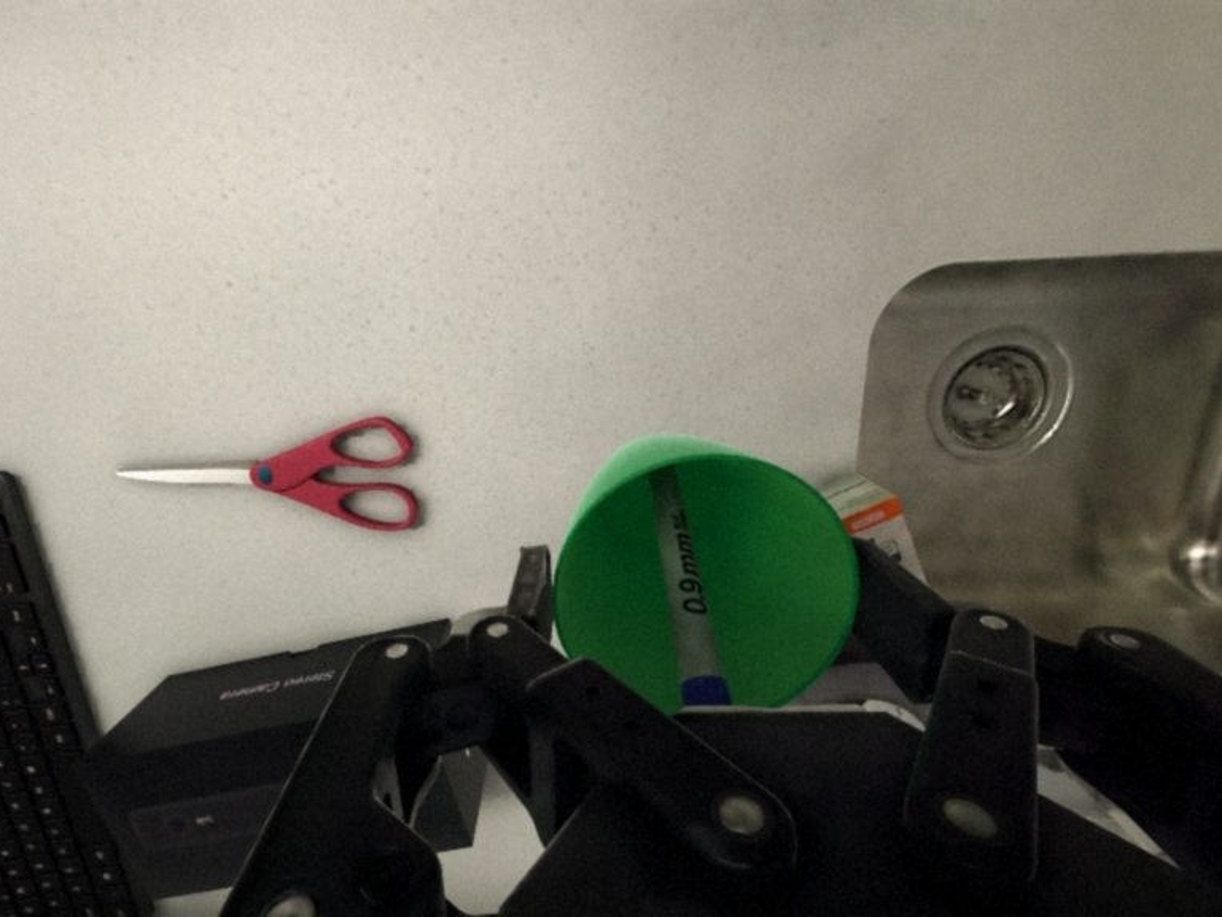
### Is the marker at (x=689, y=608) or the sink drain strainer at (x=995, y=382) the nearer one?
Pretty sure it's the marker.

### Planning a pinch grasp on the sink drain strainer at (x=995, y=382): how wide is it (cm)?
Probably around 8.0 centimeters.

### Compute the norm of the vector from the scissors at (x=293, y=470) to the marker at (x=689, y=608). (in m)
~0.257 meters

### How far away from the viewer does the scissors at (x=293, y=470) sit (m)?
About 0.325 meters from the camera.

